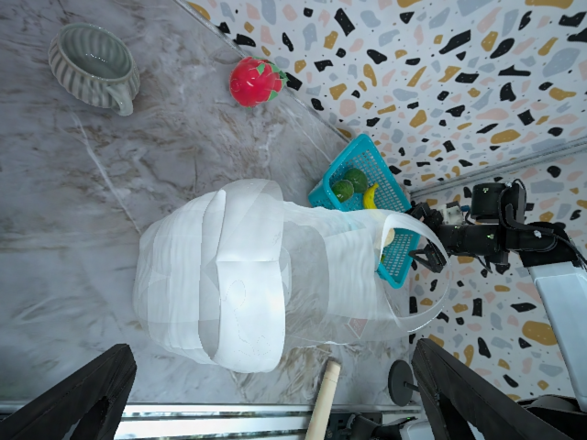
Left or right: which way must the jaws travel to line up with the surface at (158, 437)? left
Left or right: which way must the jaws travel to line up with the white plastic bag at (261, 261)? left
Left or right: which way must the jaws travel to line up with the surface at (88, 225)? left
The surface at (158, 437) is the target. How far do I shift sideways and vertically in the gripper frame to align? left: 18.8 cm; down: 36.1 cm
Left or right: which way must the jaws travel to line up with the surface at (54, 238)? left
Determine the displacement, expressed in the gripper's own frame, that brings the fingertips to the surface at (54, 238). left: 30.6 cm; down: 8.2 cm; forward: 23.7 cm
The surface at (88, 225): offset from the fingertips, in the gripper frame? left: 28.0 cm; down: 7.7 cm; forward: 26.6 cm
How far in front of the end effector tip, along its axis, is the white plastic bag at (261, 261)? 5.2 cm
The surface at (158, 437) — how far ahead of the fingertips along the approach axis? 13.8 cm
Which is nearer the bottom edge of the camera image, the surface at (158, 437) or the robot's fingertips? the surface at (158, 437)
